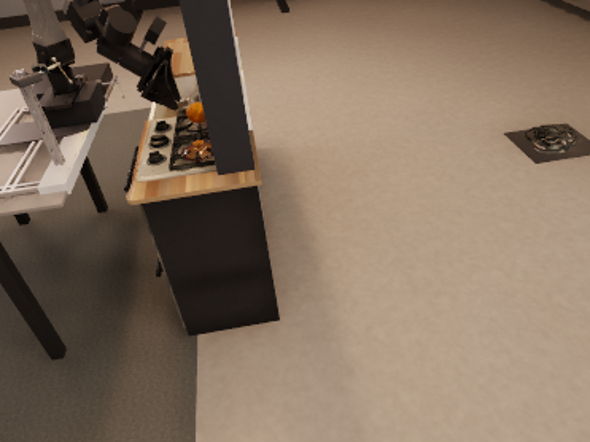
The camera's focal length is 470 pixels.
distance from camera to the point at (525,272):
1.44 m
the point at (229,344) camera distance:
1.34 m
distance from camera to the point at (331,139):
2.16 m
